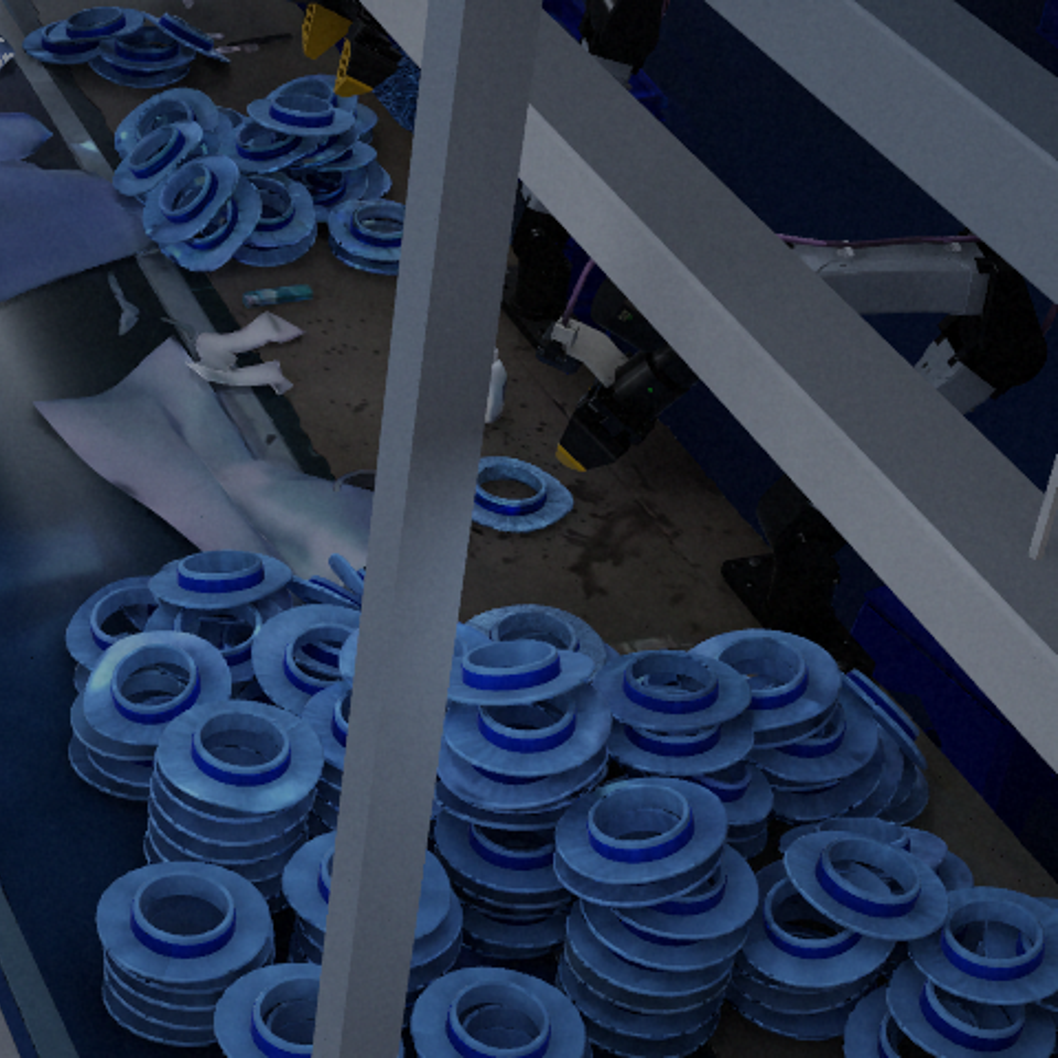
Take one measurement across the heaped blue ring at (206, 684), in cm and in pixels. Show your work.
Physical span: about 13.2 cm
Edge pixels: (90, 724), (213, 644)
Apparent span = sqrt((213 - 90)^2 + (724 - 644)^2) = 147 px
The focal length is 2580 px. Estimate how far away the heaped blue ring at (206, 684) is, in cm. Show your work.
Depth = focal length * physical span / apparent span = 2580 * 13.2 / 147 = 231.7 cm
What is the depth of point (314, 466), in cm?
271.7
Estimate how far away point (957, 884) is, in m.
2.150
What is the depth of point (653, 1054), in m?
2.034
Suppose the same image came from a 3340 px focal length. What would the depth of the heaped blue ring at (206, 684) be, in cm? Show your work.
Depth = focal length * physical span / apparent span = 3340 * 13.2 / 147 = 299.9 cm
